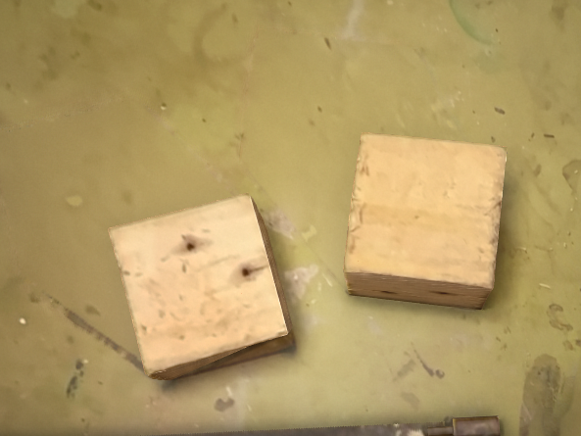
How far into the scene is the point at (567, 416), counting from the camera?

59.4 centimetres.

Can you tell how far the point at (419, 16) is from the camera?

66.3 centimetres.

Has the hacksaw located at (433, 434) got more than 20 centimetres of space between it and the camera?

Yes.

Tell me how far into the scene the light wooden block located at (216, 303) sits, measured from the camera.

54.5 centimetres.

What's nearer the camera in this picture, the point at (390, 181) or the point at (447, 46)?

The point at (390, 181).

Tell me how far into the scene the point at (429, 146) sits, measured from the camera.

55.7 centimetres.

What is the depth value of the point at (131, 351)?

61.9 centimetres.

